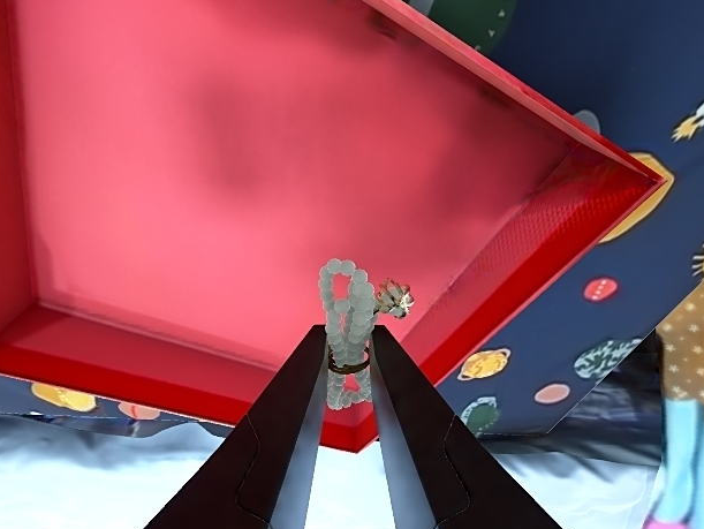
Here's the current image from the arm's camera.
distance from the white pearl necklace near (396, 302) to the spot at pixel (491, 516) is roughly 4.3 cm
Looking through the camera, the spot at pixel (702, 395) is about 26.5 cm away.
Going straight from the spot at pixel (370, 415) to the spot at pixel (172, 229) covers 18.2 cm.
